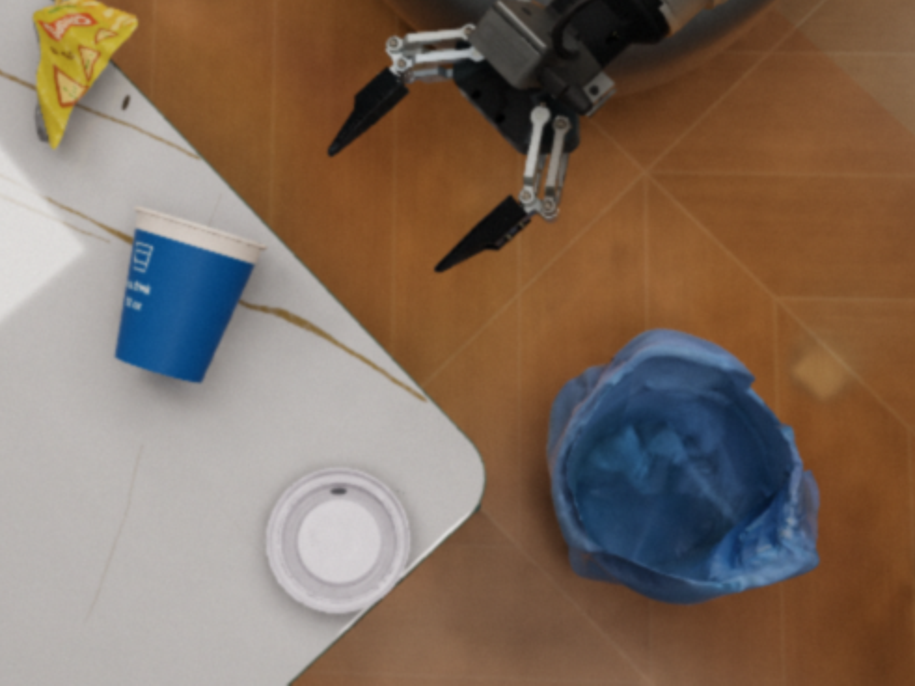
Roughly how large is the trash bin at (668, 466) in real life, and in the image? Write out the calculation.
Actual size ≈ 26.2 cm
Opposite edges: (641, 333), (713, 599)
Size in pixels = √((713 - 641)² + (599 - 333)²) = 276 px
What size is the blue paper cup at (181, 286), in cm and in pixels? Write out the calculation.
Actual size ≈ 9.6 cm
Opposite edges: (155, 372), (201, 225)
Size in pixels = √((201 - 155)² + (372 - 225)²) = 154 px
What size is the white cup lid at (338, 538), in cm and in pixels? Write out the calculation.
Actual size ≈ 9.1 cm
Opposite edges: (338, 468), (338, 613)
Size in pixels = 613 - 468 = 145 px
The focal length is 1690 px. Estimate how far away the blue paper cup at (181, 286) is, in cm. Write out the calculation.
Depth = focal length · actual size / size in pixels = 1690 · 9.6 / 154 = 105.4 cm
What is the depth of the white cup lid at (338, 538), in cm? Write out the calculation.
Depth = focal length · actual size / size in pixels = 1690 · 9.1 / 145 = 106.1 cm
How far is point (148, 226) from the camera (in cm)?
105.3
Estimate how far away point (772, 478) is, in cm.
165.1
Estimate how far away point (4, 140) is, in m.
1.14
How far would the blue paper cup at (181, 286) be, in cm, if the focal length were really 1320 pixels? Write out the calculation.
Depth = focal length · actual size / size in pixels = 1320 · 9.6 / 154 = 82.3 cm
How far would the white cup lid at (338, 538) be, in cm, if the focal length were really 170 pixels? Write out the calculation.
Depth = focal length · actual size / size in pixels = 170 · 9.1 / 145 = 10.7 cm
